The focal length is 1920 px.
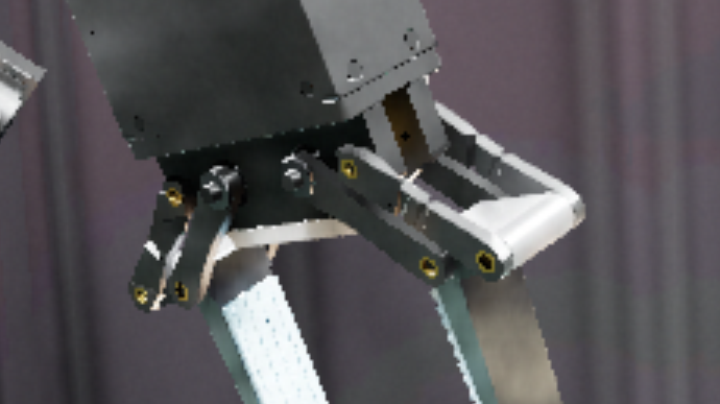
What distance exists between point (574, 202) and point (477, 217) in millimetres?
25

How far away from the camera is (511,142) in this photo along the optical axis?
6.970 ft

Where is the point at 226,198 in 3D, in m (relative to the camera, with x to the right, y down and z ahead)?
(-0.037, -0.001, 0.531)

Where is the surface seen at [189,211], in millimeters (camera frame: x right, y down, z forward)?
(-49, 3, 550)

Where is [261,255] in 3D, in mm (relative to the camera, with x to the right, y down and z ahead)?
(-30, 16, 579)

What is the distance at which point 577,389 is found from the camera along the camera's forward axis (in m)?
2.16

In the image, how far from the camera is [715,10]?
2.05 metres

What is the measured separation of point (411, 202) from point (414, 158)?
0.03m

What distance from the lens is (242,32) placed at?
49.6 centimetres

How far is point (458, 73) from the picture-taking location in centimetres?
211.8

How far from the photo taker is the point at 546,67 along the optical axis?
6.894ft

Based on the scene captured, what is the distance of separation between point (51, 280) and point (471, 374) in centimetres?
176.3

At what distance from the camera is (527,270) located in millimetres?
2149

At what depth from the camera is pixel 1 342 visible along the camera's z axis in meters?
2.17

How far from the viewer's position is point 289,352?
0.58 meters

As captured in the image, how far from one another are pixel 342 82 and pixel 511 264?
6.3cm
